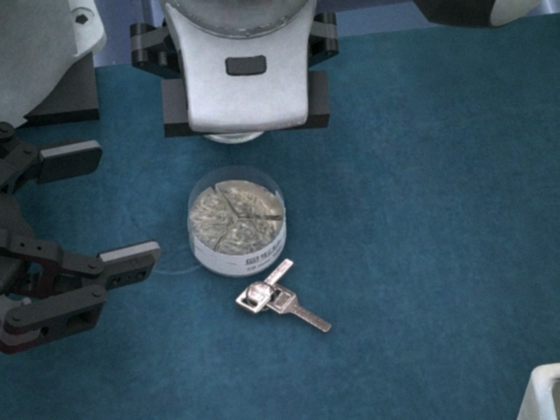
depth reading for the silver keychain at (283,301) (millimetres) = 1105
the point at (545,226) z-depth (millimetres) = 1138
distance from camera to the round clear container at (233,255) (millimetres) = 1096
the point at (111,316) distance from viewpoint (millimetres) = 1104
